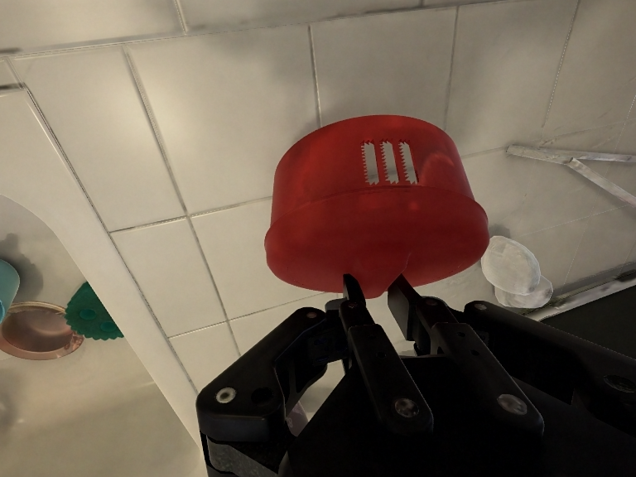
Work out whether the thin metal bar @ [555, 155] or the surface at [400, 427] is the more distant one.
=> the thin metal bar @ [555, 155]
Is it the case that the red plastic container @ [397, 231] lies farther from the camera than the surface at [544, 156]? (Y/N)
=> N
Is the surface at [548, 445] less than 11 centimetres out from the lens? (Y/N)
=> Y
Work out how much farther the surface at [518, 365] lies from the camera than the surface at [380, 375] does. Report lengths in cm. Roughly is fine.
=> around 4 centimetres
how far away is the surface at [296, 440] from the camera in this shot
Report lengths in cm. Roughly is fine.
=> around 7 centimetres
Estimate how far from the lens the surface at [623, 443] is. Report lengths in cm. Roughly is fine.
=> around 6 centimetres
